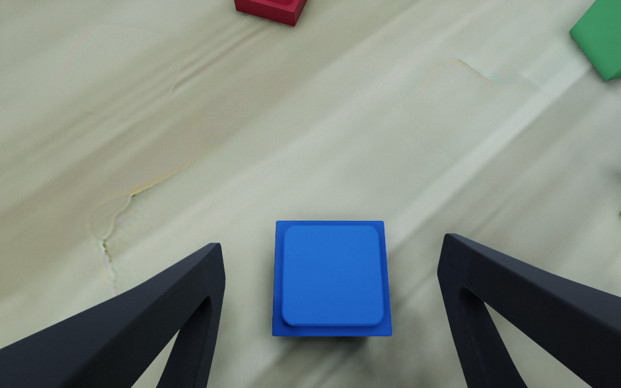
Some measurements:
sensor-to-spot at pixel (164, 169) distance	15.5 cm.
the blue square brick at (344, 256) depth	9.9 cm.
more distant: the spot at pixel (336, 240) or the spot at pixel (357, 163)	The spot at pixel (357, 163).
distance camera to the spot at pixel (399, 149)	16.0 cm.
